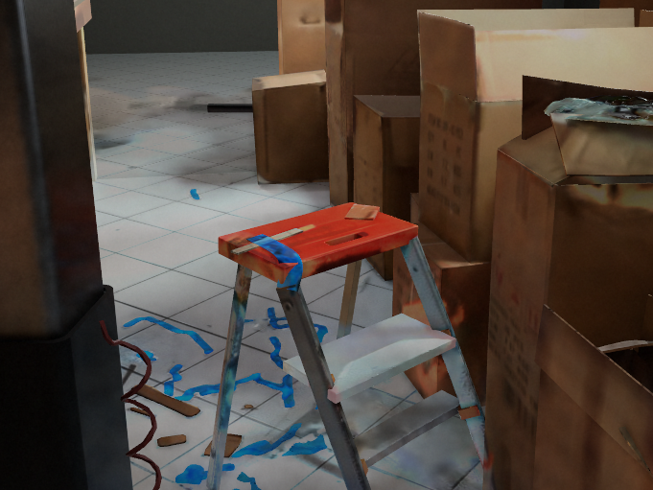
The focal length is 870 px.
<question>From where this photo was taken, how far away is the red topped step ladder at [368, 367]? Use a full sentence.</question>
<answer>The red topped step ladder at [368, 367] sits 1.69 metres from the camera.</answer>
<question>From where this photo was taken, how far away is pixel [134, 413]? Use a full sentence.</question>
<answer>Pixel [134, 413] sits 2.29 metres from the camera.</answer>
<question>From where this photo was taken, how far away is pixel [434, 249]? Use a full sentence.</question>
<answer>Pixel [434, 249] sits 2.22 metres from the camera.</answer>
